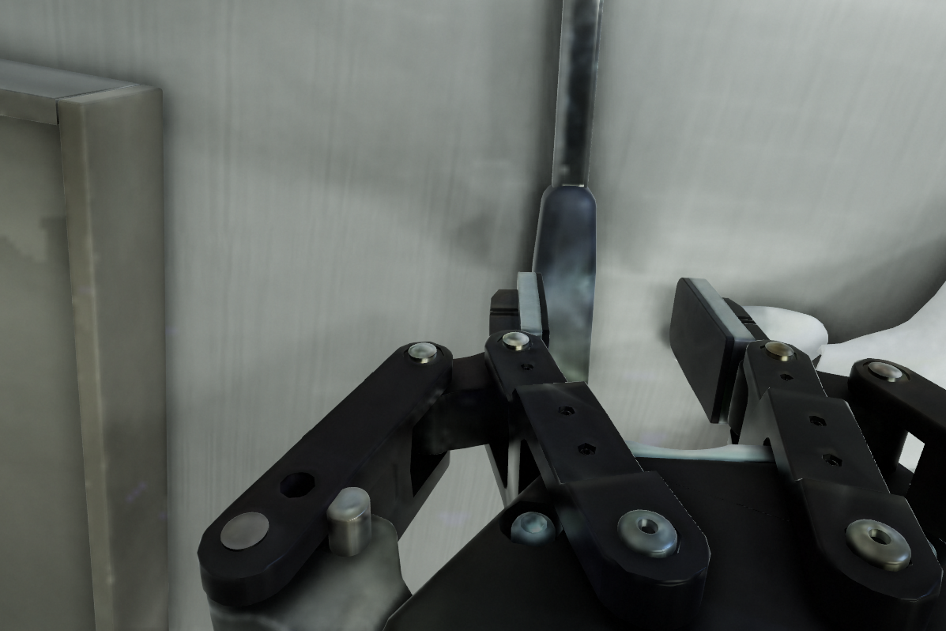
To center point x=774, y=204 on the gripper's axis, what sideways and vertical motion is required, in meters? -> right: 0.051 m, then up: 0.024 m
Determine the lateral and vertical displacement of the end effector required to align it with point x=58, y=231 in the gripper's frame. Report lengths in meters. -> left: 0.159 m, then up: 0.016 m
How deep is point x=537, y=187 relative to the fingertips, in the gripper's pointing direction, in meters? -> 0.019 m
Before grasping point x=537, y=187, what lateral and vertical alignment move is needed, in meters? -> left: 0.019 m, then up: 0.029 m
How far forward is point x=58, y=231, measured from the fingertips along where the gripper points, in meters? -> 0.011 m
